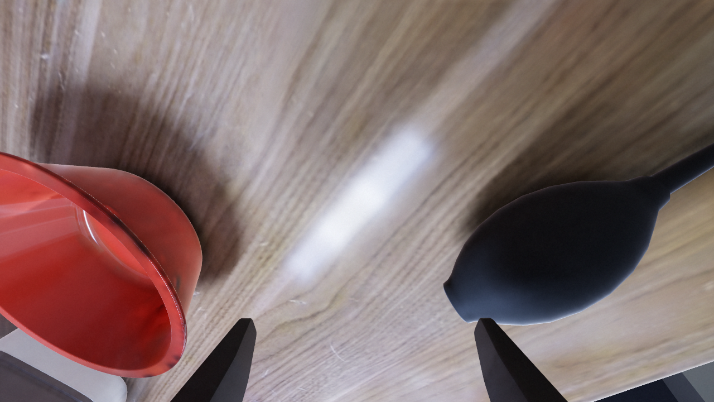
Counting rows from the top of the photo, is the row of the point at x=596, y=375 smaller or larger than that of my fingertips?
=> larger
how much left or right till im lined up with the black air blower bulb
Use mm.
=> right 77
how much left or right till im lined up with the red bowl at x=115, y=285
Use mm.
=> left 196
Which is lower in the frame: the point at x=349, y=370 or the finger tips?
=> the point at x=349, y=370
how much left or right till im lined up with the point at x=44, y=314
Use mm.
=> left 226
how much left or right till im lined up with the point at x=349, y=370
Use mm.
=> left 9
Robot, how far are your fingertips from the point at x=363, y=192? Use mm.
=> 81
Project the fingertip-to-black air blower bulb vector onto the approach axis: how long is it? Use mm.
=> 21
